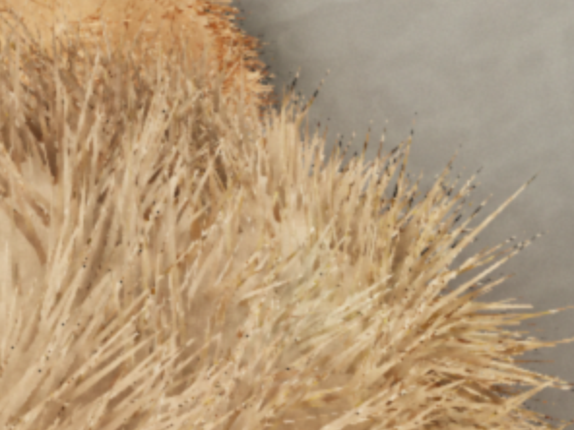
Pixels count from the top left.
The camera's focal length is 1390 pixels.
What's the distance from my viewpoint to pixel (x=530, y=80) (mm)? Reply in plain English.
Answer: It's 179 millimeters away.
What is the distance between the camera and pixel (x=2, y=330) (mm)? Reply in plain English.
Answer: The depth is 54 millimeters.
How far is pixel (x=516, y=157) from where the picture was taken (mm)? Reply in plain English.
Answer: It's roughly 178 millimeters from the lens.
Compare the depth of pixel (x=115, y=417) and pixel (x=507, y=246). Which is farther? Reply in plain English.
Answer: That would be pixel (x=507, y=246).
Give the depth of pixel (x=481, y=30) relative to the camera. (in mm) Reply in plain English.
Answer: About 183 millimeters from the camera.
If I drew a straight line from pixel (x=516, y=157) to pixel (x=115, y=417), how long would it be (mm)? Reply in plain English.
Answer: About 131 millimeters apart.
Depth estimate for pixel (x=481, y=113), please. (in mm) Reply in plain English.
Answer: Close to 181 millimeters.
